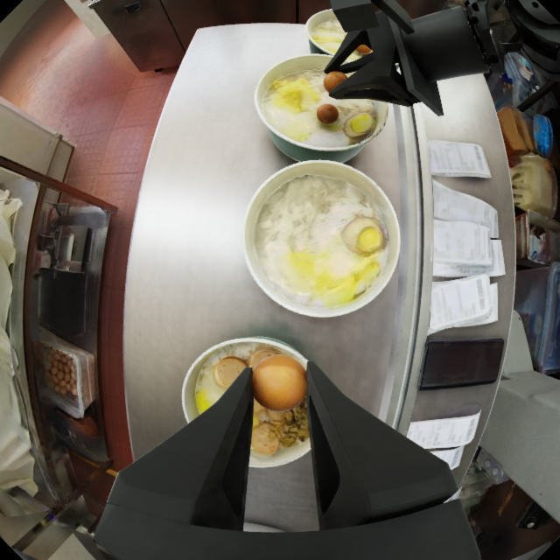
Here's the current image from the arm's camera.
Measured left/right from the fingertips, the ticket at (467, 304) sits twenty-six centimetres right.
Reaching the green bowl at (372, 187) means the fingers travel ten centimetres right, seven centimetres up and nineteen centimetres forward.
Along the gripper's pointing direction, the ticket at (467, 304) lies ahead of the fingertips by seventeen centimetres.
To point right at the white ticket at (449, 200), the image-frame shift for the gripper is up.
